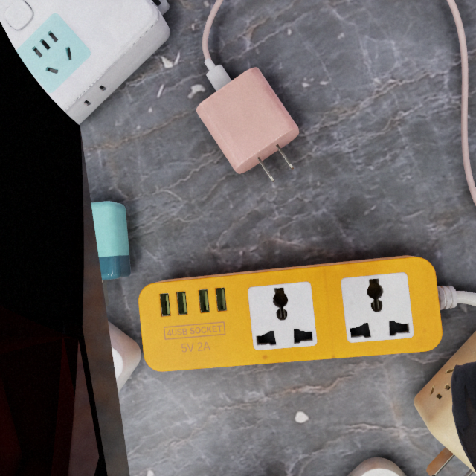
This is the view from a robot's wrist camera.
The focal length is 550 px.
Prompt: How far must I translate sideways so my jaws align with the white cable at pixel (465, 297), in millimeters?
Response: 117 millimeters right

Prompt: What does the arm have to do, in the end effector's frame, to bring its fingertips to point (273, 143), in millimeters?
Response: 15 millimeters right, 15 millimeters down and 193 millimeters forward

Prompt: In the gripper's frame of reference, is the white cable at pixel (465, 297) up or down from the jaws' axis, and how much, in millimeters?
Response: 86 millimeters down

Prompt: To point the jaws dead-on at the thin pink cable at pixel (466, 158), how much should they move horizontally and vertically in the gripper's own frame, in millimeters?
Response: 123 millimeters right and 24 millimeters down

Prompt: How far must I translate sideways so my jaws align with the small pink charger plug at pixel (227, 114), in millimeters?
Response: 10 millimeters left

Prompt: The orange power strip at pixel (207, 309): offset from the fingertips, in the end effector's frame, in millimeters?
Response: 21 millimeters left, 95 millimeters down and 150 millimeters forward

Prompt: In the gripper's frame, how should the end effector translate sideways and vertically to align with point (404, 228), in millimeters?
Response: 91 millimeters right and 62 millimeters down

